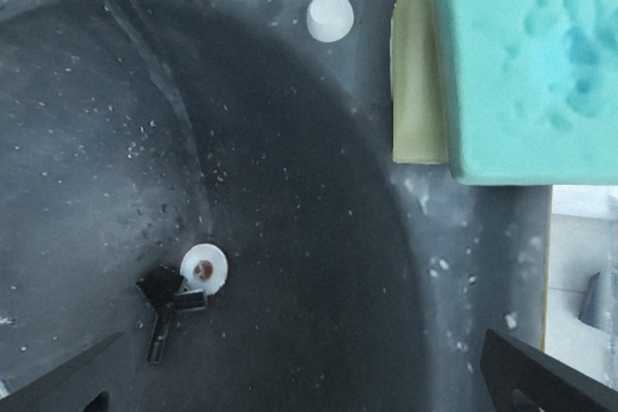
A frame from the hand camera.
I need the distance from the fingertips to the white cap. Don't use digits.
Answer: Seventeen centimetres
Does the end effector need a leftward or rightward shift to align with the white drain?
Answer: Left
Left or right: which way must the jaws travel to line up with the teal sponge at (563,83)?
Answer: Right
The teal sponge at (563,83): how far above or below the gripper axis, as the wrist camera sees it? Don't use digits.
Answer: Up by seven centimetres
up or down in the cam view to aim at the spot at (606,177)
Answer: Up
Lateral offset, tool tip to the black bracket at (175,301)? Don't use digits.
Answer: Left by thirteen centimetres
